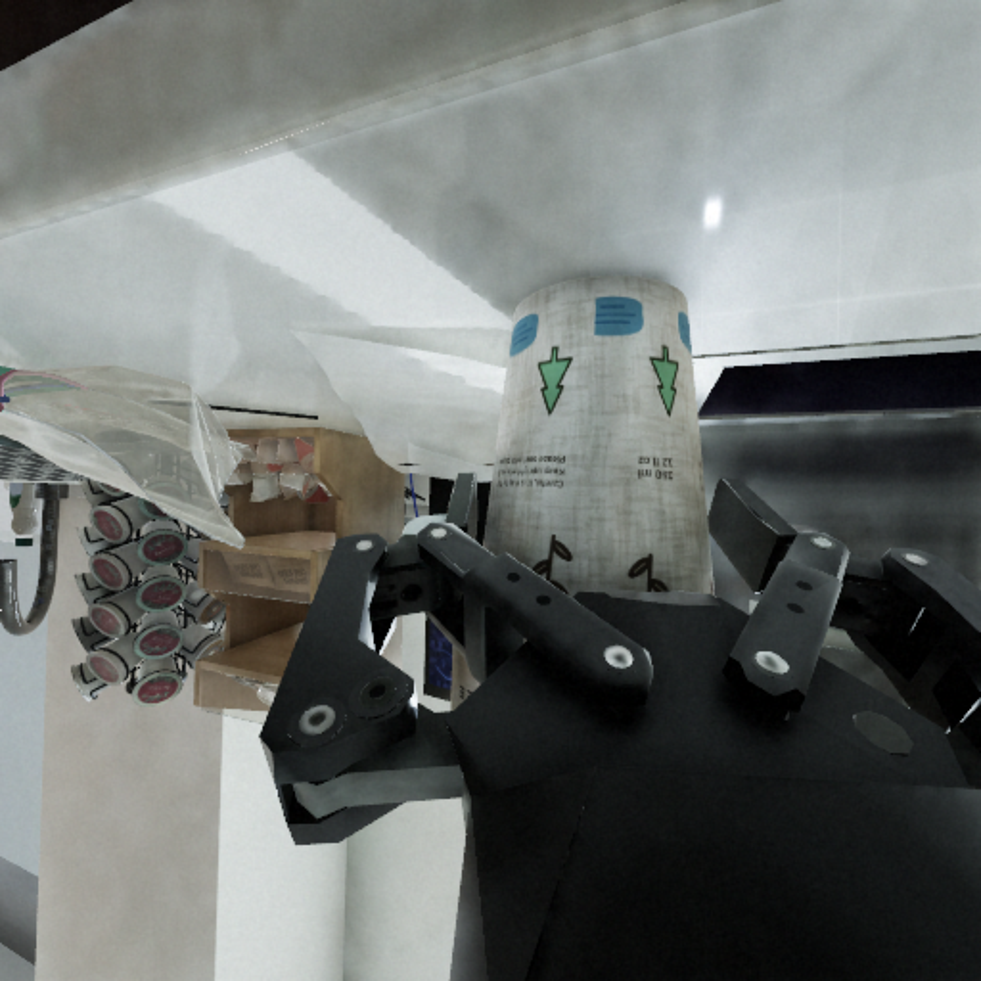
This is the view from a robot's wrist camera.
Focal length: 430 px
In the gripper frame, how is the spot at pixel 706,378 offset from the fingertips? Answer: Right: 2.9 inches, then up: 0.9 inches, then forward: 3.1 inches.
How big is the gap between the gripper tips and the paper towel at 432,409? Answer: About 7.1 inches.
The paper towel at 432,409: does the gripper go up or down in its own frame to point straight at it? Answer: Down.
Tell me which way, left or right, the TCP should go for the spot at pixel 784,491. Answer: Right.
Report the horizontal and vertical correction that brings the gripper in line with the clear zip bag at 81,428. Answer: Left: 8.2 inches, then up: 0.6 inches.
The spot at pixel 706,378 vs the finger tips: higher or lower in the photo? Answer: Higher.
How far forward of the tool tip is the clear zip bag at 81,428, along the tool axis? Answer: About 0.5 inches.
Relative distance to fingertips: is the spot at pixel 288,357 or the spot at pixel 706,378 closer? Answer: The spot at pixel 706,378.
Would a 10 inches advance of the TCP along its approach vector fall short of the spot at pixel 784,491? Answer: Nope.
